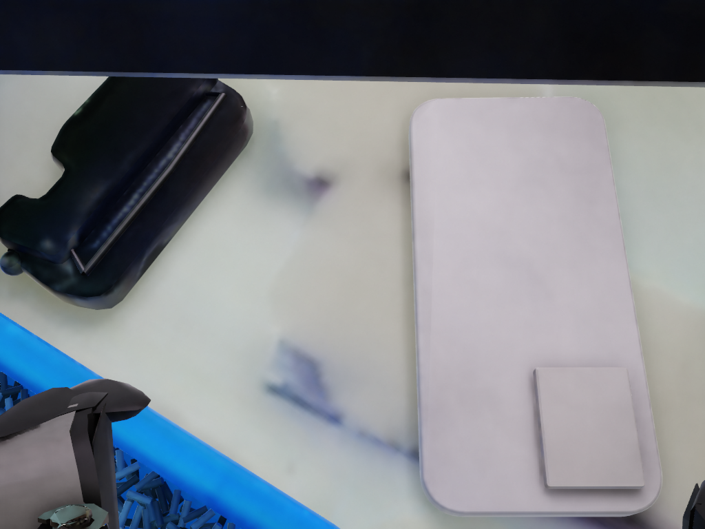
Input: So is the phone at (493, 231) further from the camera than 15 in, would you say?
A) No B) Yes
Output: A)
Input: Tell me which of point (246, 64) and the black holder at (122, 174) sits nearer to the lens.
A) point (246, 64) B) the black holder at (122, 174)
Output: A)
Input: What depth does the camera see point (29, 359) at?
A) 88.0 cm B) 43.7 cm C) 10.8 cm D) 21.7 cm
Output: D)
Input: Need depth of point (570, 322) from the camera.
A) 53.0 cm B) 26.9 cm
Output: B)
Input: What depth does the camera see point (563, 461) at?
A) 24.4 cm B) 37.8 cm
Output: A)
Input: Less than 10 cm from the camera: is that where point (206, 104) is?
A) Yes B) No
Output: B)
